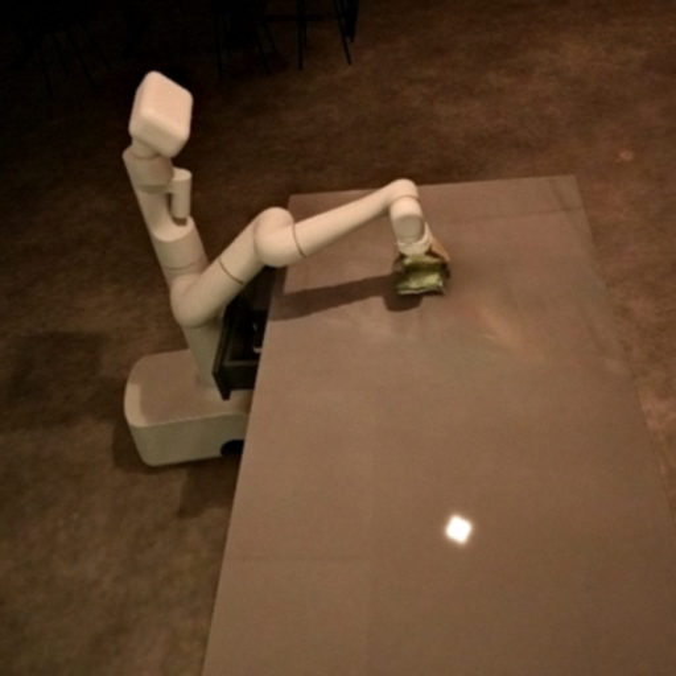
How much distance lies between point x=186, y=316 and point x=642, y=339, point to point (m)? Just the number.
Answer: 1.82
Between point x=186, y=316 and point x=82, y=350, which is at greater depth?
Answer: point x=82, y=350
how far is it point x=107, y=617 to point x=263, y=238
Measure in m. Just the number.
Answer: 1.41
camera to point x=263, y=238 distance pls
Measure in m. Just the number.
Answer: 1.78
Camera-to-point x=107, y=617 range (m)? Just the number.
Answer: 2.31
